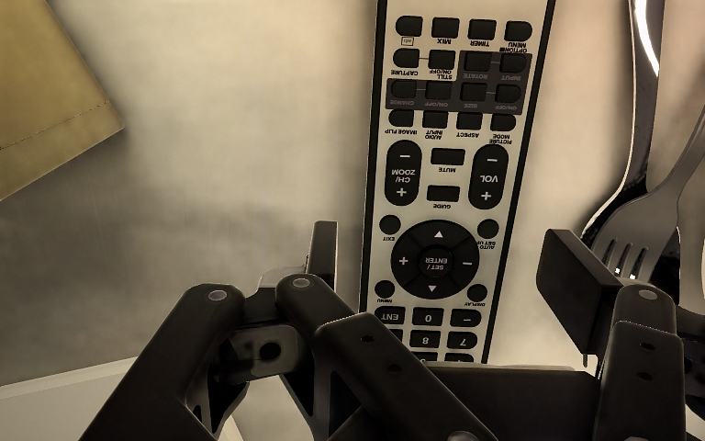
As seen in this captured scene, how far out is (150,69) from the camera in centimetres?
17.1

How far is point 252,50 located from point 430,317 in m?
0.111

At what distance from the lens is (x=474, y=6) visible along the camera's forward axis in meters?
0.143

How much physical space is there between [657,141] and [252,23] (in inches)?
5.74

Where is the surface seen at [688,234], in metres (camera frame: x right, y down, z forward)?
(0.129, 0.005, 0.196)

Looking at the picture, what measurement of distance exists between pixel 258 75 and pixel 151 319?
111 millimetres

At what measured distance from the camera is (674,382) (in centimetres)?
8.6

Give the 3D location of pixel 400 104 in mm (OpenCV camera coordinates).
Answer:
(15, -35, 154)

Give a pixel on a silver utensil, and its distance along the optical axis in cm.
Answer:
[643,214], 18.2 cm

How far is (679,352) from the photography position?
94mm

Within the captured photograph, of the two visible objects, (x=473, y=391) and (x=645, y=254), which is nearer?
(x=473, y=391)

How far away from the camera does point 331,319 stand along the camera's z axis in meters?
0.106

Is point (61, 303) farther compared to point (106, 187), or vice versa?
point (61, 303)

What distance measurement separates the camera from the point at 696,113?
17.7 centimetres

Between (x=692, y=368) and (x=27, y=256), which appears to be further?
(x=27, y=256)

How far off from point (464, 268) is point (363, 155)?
53 millimetres

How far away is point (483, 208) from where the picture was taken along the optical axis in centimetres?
16.7

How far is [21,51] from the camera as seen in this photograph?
0.462ft
